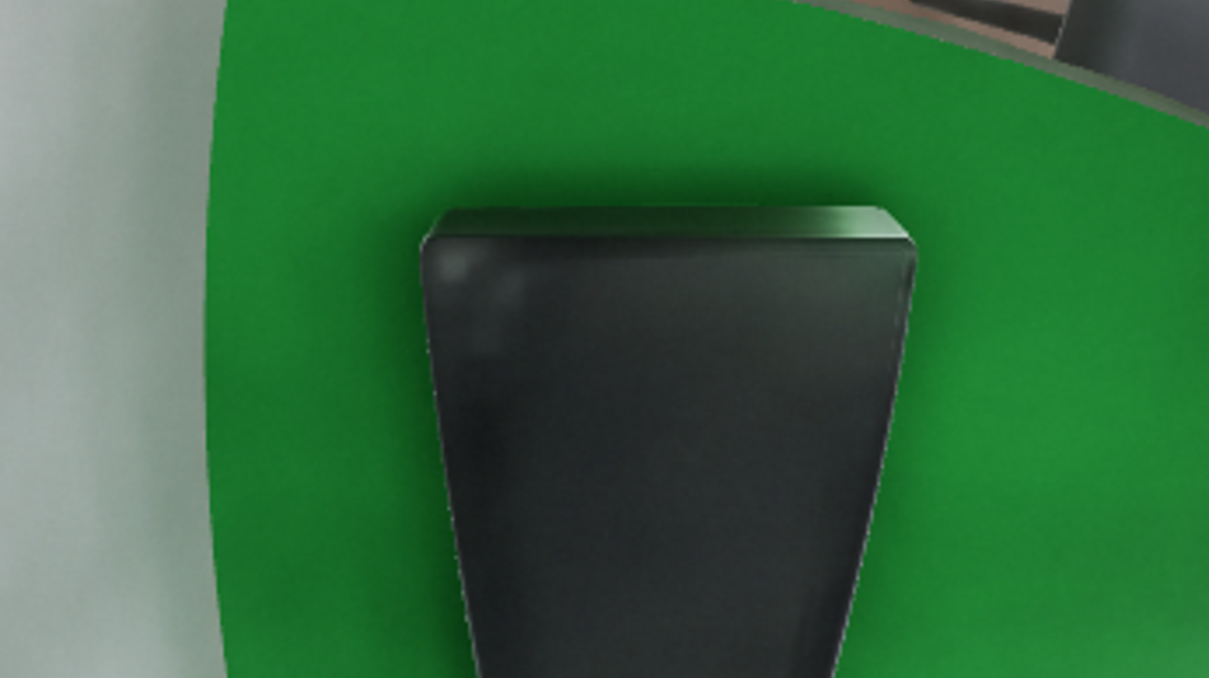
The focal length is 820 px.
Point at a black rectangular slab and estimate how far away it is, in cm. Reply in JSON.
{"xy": [620, 414], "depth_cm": 13.4}
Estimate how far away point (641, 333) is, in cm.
12.8
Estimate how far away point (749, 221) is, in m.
0.129
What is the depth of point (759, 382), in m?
0.132
